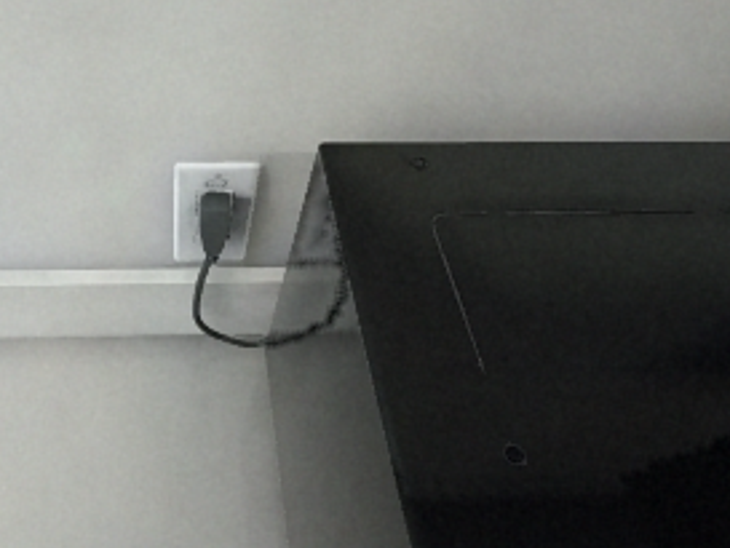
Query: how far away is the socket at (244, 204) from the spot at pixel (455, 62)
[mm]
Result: I'd say 186 millimeters.
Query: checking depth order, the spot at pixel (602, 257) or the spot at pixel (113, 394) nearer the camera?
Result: The spot at pixel (602, 257) is in front.
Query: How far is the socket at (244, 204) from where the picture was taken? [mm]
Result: Maybe 455 millimeters.
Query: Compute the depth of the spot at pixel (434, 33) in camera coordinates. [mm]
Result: The spot at pixel (434, 33) sits about 398 millimeters away.
